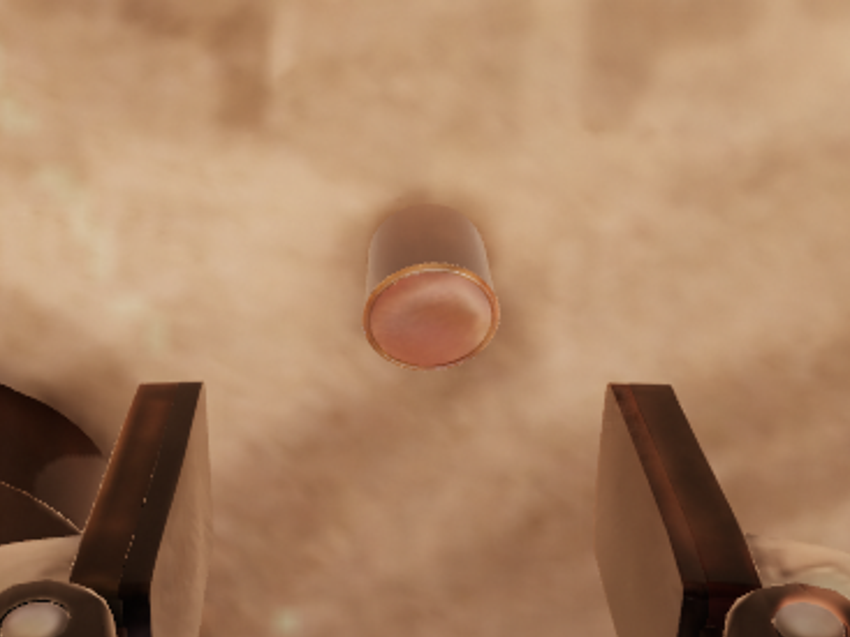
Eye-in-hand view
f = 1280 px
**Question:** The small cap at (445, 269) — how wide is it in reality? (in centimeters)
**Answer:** 1.9 cm.

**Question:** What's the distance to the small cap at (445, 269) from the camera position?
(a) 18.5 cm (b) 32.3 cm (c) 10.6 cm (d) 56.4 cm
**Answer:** a

